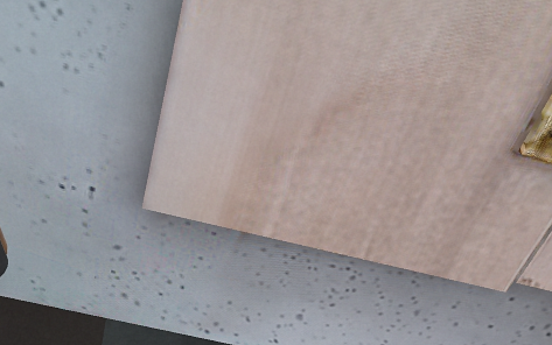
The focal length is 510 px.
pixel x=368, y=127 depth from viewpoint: 19.4 centimeters
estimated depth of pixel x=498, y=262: 23.0 centimeters
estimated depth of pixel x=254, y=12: 17.1 centimeters
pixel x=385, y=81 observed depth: 18.5 centimeters
